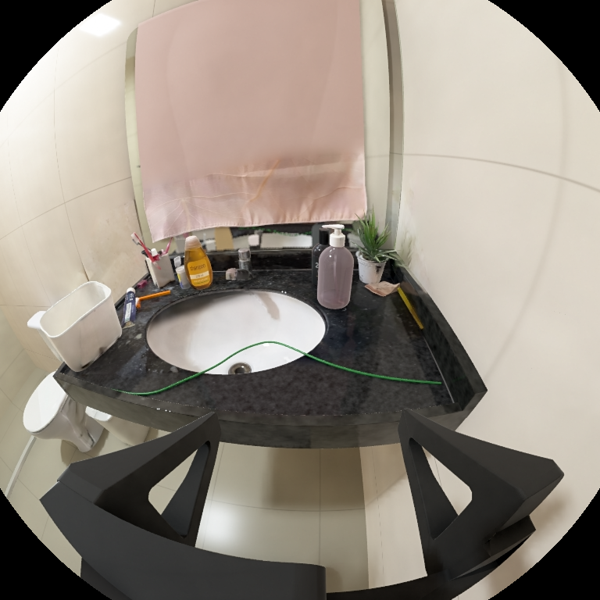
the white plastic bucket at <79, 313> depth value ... 400 millimetres.
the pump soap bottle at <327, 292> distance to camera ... 499 millimetres.
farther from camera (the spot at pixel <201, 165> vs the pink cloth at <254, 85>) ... The spot at pixel <201, 165>.
